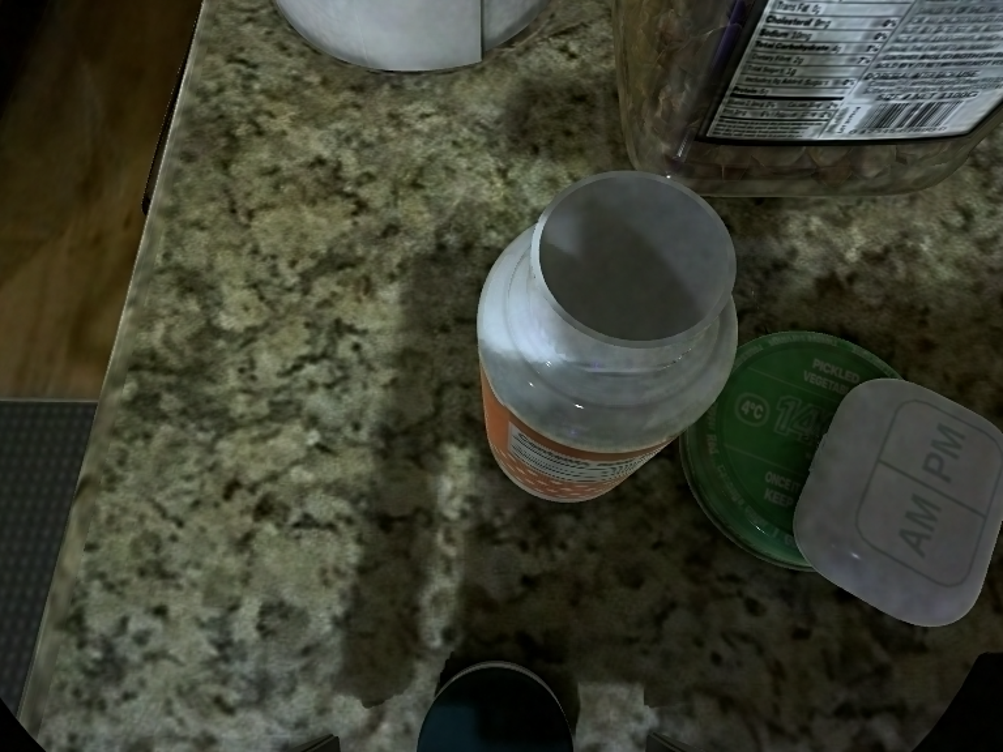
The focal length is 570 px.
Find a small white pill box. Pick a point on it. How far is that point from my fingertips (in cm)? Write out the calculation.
Where the fingertips would meet: pixel (493, 750), depth: about 14.0 cm
Small white pill box: pixel (878, 503), depth: about 13.9 cm
Ahead = object depth - fingertip depth = 13.9 - 14.0 = -0.1 cm
Right of the fingertips: about 9.4 cm
Down from the fingertips: about -6.1 cm
Distance = sqrt(ahead^2 + right^2 + down^2) = sqrt((-0.1)^2 + 9.4^2 + (-6.1)^2) = 11.2 cm
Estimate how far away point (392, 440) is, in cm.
18.4
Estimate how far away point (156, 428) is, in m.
0.185
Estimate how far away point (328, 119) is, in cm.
22.8
